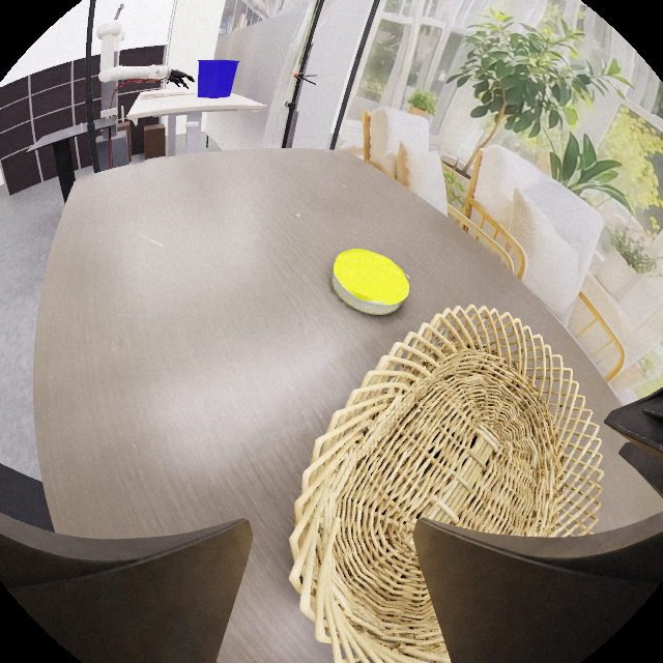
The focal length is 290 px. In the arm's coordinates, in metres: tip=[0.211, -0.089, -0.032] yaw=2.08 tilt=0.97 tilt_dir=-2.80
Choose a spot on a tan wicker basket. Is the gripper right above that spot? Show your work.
Tan wicker basket: pixel (342, 581)
Going straight down, the gripper lands at: (314, 530)
Offset right in the image ≈ 0.026 m
Offset up in the image ≈ -0.035 m
Image right, in the arm's axes = (cos(yaw), sin(yaw)) = (cos(2.08), sin(2.08)) = (-0.487, 0.873)
Image up, in the arm's axes = (-sin(yaw), cos(yaw)) = (-0.873, -0.487)
Move = offset right · image right + offset up · image up = 0.026 · (-0.487, 0.873) + (-0.035) · (-0.873, -0.487) = (0.018, 0.040) m
New position = tip + move = (0.211, -0.089) + (0.018, 0.040) = (0.229, -0.049) m
Distance to move = √(0.018² + 0.040²) = 0.044 m
Lined up (within 0.02 m)? 0.044 ≥ 0.02, so no
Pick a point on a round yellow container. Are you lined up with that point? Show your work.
Round yellow container: pixel (366, 281)
Going straight down, the gripper lands at: (314, 530)
Offset right in the image ≈ 0.057 m
Offset up in the image ≈ 0.236 m
Image right, in the arm's axes = (cos(yaw), sin(yaw)) = (cos(2.08), sin(2.08)) = (-0.487, 0.873)
Image up, in the arm's axes = (-sin(yaw), cos(yaw)) = (-0.873, -0.487)
Move = offset right · image right + offset up · image up = 0.057 · (-0.487, 0.873) + 0.236 · (-0.873, -0.487) = (-0.234, -0.065) m
New position = tip + move = (0.211, -0.089) + (-0.234, -0.065) = (-0.023, -0.154) m
Distance to move = √((-0.234)² + (-0.065)²) = 0.243 m
Lined up (within 0.02 m)? 0.243 ≥ 0.02, so no
